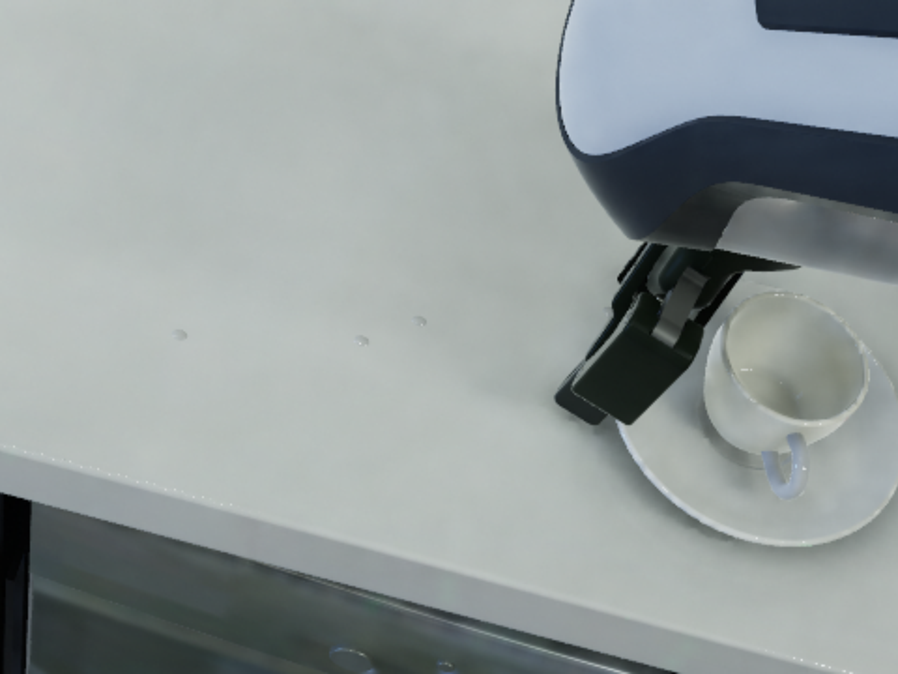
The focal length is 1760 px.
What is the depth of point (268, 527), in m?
0.693
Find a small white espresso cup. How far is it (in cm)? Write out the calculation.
Position in the image: (781, 382)
Edge pixels: (736, 447), (828, 307)
Apparent size = √((828 - 736)² + (447 - 307)²) = 168 px
Real size ≈ 6.8 cm
Distance = focal length · real size / apparent size = 1760 · 6.8 / 168 = 71.2 cm
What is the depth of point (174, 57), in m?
0.809
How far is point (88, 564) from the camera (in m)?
0.772
